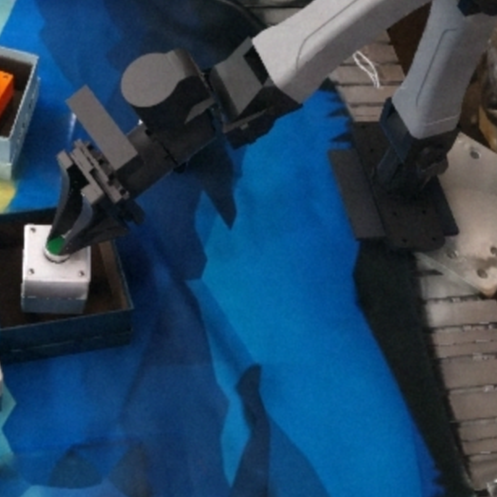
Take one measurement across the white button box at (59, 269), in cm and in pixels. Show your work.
Real size ≈ 7.1 cm
Opposite edges: (22, 268), (90, 271)
Size in pixels = sqrt((90 - 22)^2 + (271 - 268)^2) = 68 px
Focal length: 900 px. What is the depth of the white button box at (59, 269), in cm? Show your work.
Distance from the camera = focal length * real size / size in pixels = 900 * 7.1 / 68 = 94.0 cm
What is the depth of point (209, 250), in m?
1.103
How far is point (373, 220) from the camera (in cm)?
113.3
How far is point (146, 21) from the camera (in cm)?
129.2
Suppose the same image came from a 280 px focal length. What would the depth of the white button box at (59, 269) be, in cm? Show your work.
Distance from the camera = focal length * real size / size in pixels = 280 * 7.1 / 68 = 29.2 cm
